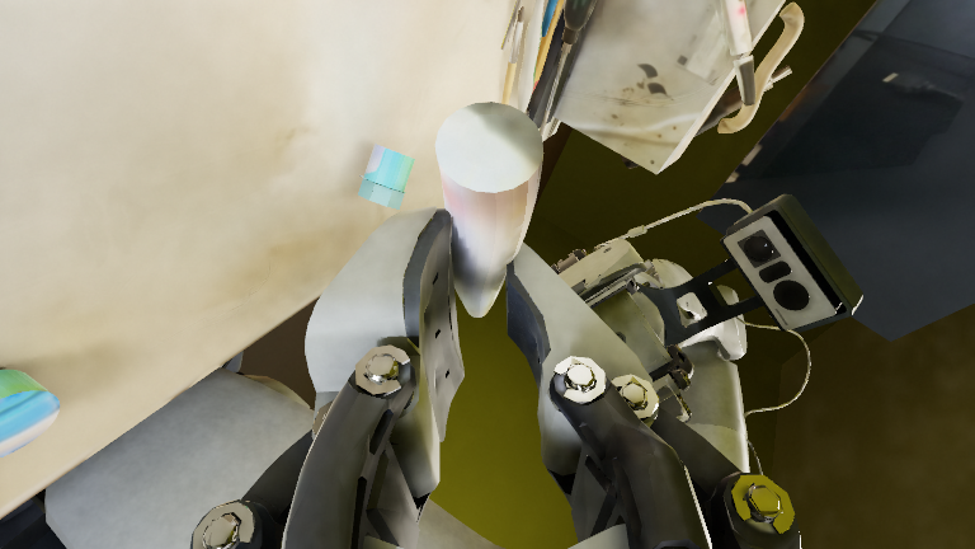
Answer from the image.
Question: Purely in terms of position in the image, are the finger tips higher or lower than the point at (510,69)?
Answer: Lower.

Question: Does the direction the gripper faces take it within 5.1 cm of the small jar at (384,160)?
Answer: No.

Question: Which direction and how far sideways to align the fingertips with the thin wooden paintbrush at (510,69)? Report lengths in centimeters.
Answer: Right: 3.5 cm.

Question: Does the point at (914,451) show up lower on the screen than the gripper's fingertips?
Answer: Yes.

